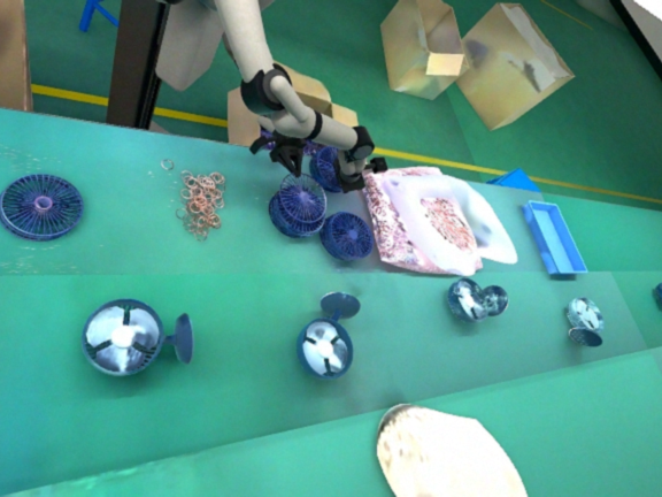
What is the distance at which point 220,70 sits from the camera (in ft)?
7.251

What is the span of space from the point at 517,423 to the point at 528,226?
33.99 inches

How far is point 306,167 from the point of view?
1.251m

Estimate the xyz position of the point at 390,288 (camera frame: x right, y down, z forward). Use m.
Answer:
(0.172, 0.119, 1.232)

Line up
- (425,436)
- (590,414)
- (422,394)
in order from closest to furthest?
1. (425,436)
2. (422,394)
3. (590,414)

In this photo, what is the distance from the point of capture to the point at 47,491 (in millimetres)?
628

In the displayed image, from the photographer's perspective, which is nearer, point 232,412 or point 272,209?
point 232,412

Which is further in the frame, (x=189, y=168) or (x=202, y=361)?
(x=189, y=168)

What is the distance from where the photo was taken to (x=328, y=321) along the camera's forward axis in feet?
3.313

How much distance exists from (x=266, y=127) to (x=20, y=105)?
98.3 cm

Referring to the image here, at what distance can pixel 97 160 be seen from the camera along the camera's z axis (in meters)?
0.899

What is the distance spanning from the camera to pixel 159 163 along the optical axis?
3.222 ft

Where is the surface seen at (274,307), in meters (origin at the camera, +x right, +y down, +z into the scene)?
(-0.144, 0.147, 0.995)

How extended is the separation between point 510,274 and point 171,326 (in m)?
1.263

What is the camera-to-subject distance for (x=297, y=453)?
0.878 meters

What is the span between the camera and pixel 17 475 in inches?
24.29

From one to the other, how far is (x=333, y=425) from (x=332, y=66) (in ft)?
8.122
